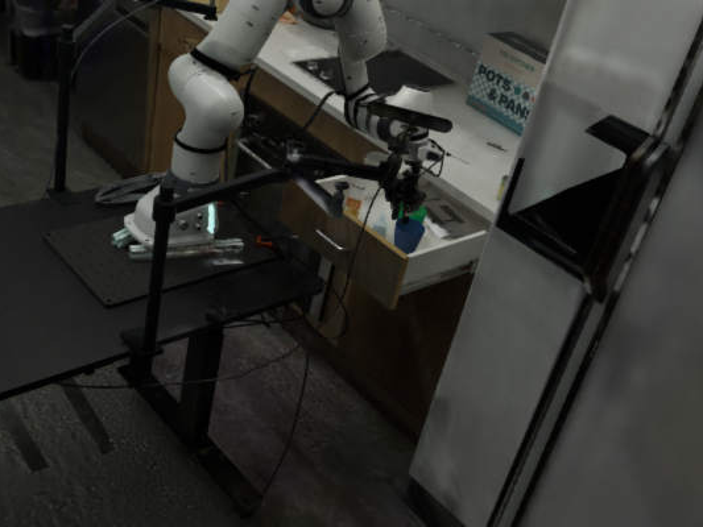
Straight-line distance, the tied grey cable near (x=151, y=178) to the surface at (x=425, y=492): 114 cm.
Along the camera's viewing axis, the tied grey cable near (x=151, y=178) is 236 cm out.
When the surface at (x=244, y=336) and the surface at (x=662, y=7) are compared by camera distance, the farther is the surface at (x=244, y=336).
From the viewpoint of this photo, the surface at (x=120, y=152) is 377 cm away.
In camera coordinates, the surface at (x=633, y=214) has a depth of 182 cm.
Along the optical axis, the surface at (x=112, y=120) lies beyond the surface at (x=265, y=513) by 127 cm.
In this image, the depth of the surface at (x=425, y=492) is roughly 255 cm.
